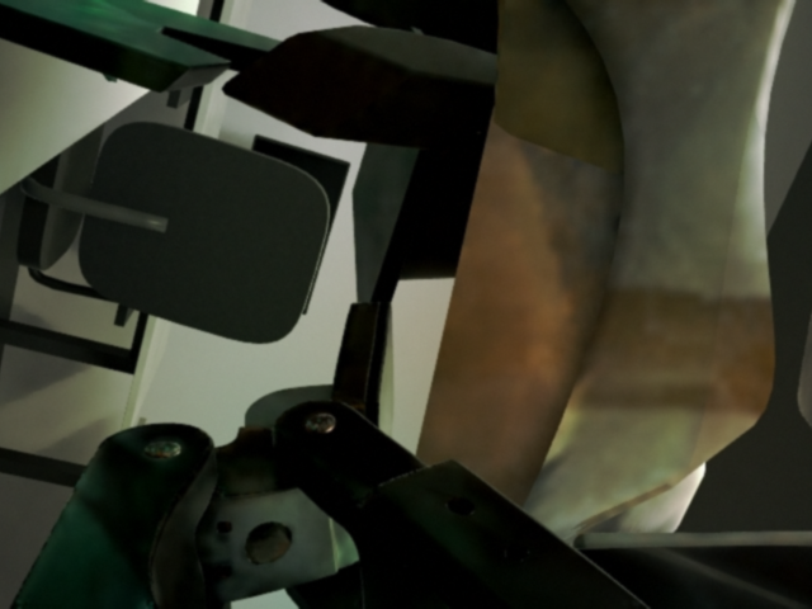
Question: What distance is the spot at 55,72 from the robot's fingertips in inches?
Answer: 14.5in.

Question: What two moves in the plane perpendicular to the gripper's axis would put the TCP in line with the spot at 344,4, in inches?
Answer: Left 1.9in, up 2.0in.

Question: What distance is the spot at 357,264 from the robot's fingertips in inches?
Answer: 2.6in.

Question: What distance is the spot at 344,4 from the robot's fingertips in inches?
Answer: 5.0in.

